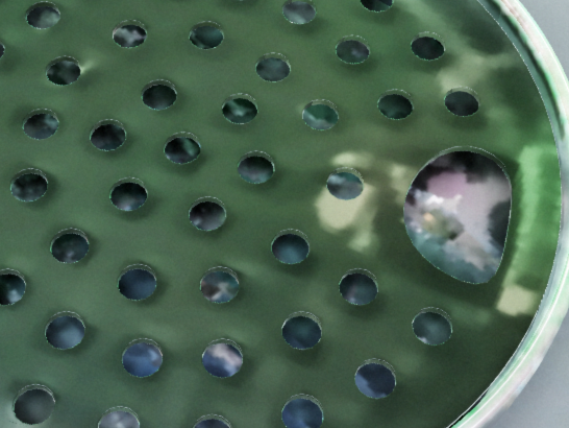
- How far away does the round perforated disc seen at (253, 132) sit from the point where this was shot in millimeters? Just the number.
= 145
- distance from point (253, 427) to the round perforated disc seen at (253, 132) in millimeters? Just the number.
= 36
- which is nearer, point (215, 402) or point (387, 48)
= point (215, 402)
